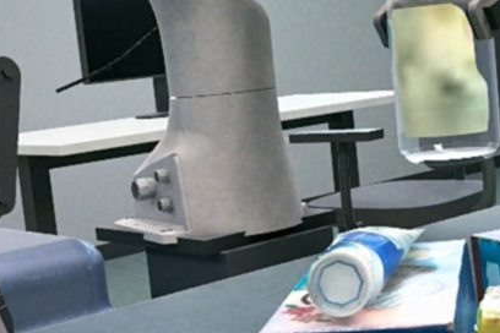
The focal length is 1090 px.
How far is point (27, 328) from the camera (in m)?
0.96
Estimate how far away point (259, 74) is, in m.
1.08
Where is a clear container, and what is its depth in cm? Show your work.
Position in the image: (436, 113)
Edge pixels: (391, 62), (494, 53)
Size in pixels = √((494 - 391)² + (62 - 53)²) = 103 px
Physical size ≈ 5.6 cm
Depth = focal length · physical size / size in pixels = 1090 · 5.6 / 103 = 59.3 cm
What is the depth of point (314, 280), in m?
0.54
